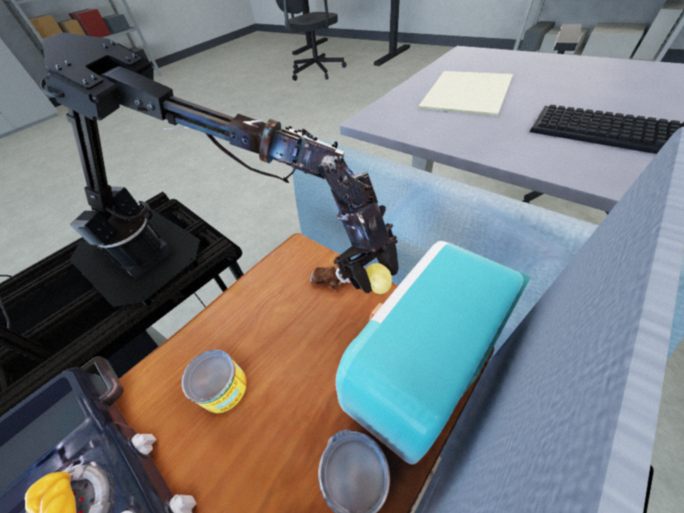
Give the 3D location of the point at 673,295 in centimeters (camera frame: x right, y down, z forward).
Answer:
(12.2, 1.5, 11.5)

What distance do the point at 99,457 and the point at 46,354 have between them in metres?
0.333

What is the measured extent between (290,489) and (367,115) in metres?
0.881

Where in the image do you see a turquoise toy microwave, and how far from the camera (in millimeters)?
(404, 379), 251 millimeters

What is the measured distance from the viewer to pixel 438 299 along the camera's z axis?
0.302 meters

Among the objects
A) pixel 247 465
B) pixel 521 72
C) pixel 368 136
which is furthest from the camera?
pixel 521 72

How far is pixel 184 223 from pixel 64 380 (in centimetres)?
44.2

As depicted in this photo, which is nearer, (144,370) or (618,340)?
(618,340)

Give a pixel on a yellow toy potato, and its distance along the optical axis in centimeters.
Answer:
[379, 284], 39.1 centimeters

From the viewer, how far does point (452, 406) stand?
0.238 m

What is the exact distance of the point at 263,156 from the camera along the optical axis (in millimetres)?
329

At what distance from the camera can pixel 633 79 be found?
86.6cm

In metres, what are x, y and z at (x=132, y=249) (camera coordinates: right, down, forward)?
(-0.386, -0.013, 0.511)

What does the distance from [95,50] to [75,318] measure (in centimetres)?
52.7

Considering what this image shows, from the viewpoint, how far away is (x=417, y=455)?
256mm

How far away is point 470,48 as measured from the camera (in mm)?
1166

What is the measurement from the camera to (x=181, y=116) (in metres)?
0.327

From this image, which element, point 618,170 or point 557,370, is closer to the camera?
point 557,370

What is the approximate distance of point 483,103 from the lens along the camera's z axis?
835 mm

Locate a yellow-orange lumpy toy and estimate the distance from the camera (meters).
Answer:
(60, 507), 0.268 meters
